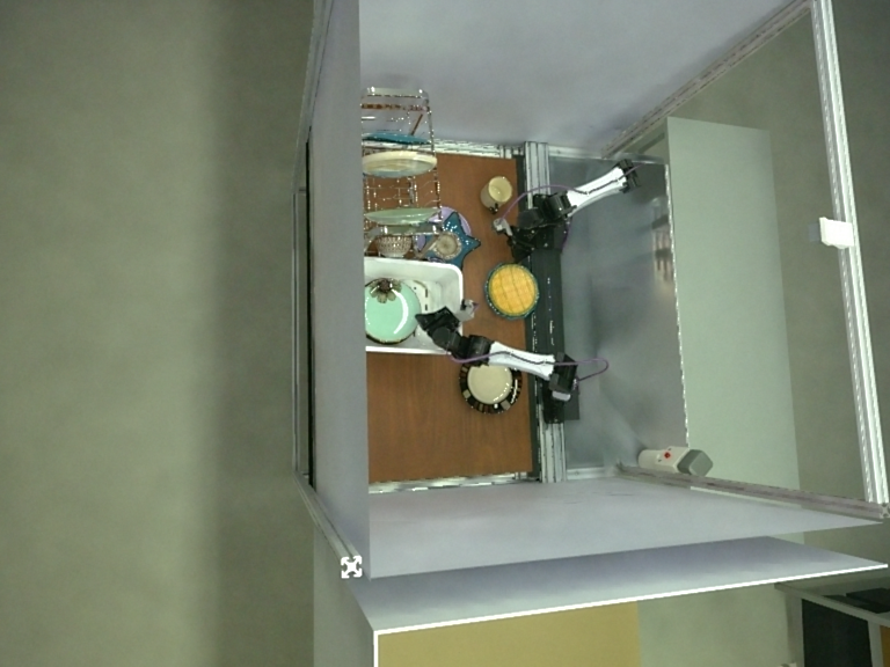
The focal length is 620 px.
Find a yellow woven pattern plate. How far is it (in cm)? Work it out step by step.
Location: (505, 283)
Endpoints: (494, 272), (530, 307)
Size in the image = sqrt((530 - 494)**2 + (307 - 272)**2) = 50 px
True size ~ 17.5 cm
Depth = focal length * true size / size in the image = 620 * 17.5 / 50 = 217.0 cm
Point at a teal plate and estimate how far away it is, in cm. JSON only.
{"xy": [377, 136], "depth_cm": 156.2}
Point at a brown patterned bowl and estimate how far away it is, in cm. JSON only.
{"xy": [387, 246], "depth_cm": 191.5}
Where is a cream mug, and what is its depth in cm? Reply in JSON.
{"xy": [491, 199], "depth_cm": 209.7}
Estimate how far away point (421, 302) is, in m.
2.035
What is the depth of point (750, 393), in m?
2.443
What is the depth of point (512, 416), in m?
2.107
